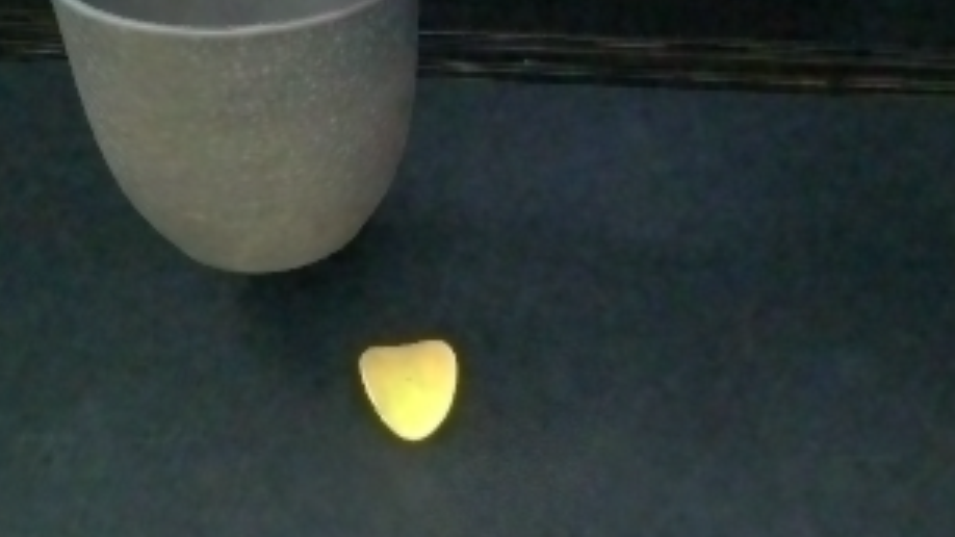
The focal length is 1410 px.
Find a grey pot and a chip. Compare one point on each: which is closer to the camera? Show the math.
Grey pot: pixel (288, 126), depth ~ 45.5 cm
Chip: pixel (410, 410), depth ~ 51.1 cm
Comparison: 45.5 < 51.1
Closer: grey pot
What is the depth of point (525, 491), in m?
0.489
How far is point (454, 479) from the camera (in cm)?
49.2
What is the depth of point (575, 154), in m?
0.655
